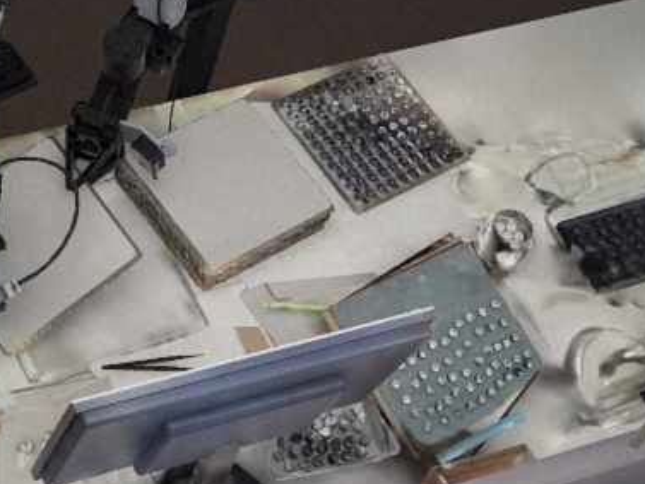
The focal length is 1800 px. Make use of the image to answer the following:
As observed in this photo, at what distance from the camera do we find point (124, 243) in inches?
91.15

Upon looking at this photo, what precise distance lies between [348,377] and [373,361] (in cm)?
4.6

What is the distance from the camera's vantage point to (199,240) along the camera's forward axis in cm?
240.5

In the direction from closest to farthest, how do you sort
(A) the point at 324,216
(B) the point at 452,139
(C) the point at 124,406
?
(C) the point at 124,406 → (A) the point at 324,216 → (B) the point at 452,139

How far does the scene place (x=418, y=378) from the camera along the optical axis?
2387 mm

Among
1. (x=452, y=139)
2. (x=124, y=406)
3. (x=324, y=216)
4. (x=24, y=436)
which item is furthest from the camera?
(x=452, y=139)

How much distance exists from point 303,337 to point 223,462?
300mm

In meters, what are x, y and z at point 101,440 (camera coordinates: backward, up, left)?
(-1.983, -0.219, 0.244)

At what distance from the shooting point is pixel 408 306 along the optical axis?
2445 millimetres

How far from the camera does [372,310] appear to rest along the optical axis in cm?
242.7

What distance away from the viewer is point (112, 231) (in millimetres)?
2322

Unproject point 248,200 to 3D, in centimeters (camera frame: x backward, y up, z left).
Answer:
(-246.0, 5.6, 10.0)

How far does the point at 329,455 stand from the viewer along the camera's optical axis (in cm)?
232.3

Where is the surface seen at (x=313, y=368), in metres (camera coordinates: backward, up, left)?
(-2.023, -0.142, 0.010)

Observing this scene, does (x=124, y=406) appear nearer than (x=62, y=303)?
Yes

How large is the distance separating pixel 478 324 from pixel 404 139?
1.087ft

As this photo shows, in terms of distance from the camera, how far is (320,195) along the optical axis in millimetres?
2494

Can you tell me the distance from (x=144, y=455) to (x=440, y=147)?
2.564 ft

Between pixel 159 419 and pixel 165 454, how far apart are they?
84mm

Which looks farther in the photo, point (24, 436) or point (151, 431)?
point (24, 436)

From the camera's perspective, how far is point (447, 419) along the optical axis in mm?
2358

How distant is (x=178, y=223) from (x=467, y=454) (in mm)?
490

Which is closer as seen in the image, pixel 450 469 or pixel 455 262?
pixel 450 469
